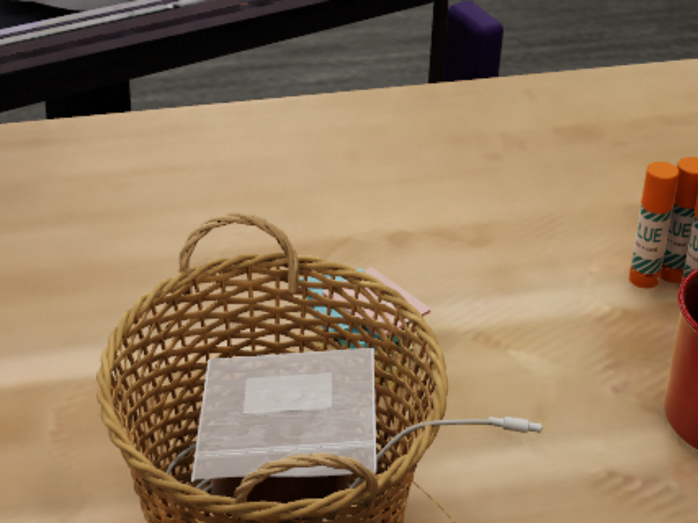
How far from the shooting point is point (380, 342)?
31.63 inches

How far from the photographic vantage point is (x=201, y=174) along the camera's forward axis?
42.91 inches

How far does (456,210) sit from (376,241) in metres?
0.065

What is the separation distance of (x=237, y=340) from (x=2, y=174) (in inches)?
9.50

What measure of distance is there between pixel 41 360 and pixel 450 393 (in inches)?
9.34

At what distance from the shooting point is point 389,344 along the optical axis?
0.796m

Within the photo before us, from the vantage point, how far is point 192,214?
1051mm

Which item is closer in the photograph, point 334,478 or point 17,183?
point 334,478

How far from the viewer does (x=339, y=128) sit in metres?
1.143

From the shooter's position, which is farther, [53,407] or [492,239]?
[492,239]

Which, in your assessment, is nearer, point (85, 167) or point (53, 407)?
point (53, 407)

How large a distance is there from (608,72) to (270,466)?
640 millimetres

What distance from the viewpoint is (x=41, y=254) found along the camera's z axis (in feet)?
3.317

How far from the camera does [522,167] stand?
1.108 m

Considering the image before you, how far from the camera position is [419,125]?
1149mm

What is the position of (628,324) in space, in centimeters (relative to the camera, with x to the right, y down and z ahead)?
(16.9, 3.8, 97.1)

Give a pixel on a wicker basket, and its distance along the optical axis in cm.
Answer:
[380,487], 69.1 cm

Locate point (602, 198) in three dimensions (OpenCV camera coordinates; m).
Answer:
(0.170, -0.042, 1.080)
